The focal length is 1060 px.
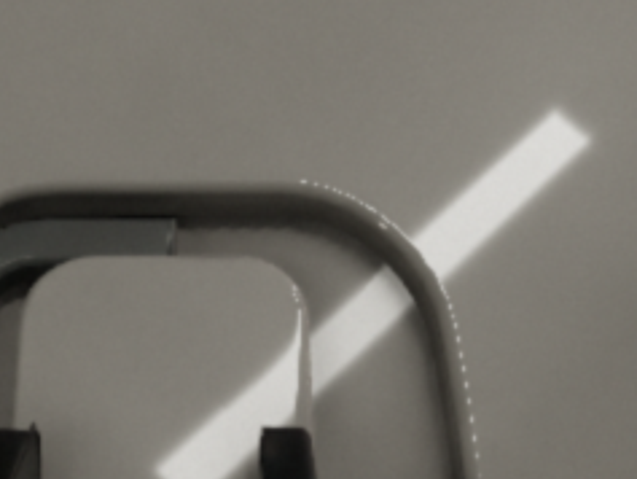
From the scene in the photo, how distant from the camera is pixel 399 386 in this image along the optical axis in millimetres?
182

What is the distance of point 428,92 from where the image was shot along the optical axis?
19.5 centimetres

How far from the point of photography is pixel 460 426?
17.1 centimetres

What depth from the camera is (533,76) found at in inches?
7.82

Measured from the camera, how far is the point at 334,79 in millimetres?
195

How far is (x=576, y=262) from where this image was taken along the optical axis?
7.23 inches

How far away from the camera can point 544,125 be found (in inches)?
7.66

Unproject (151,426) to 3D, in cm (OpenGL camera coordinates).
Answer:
(-2.6, -2.9, -16.6)

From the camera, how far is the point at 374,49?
198 millimetres

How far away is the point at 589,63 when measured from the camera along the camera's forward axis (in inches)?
7.91
